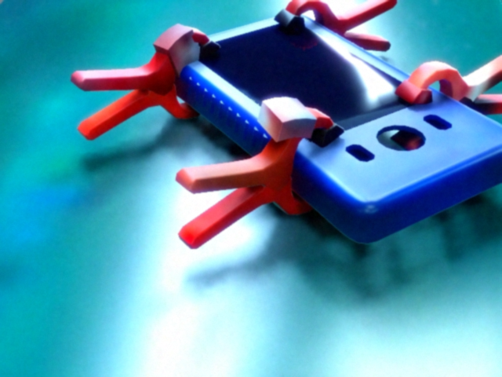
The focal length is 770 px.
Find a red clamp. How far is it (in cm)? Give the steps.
Location: (256, 181)
Endpoints: (183, 242), (330, 119)
Size in pixels = √((330 − 183)² + (242 − 119)²) = 192 px
True size ≈ 9.3 cm
Distance from the camera = focal length × true size / size in pixels = 770 × 9.3 / 192 = 37.3 cm
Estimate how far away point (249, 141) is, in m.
0.413
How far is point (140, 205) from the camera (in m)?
0.412
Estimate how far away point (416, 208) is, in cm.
36.1
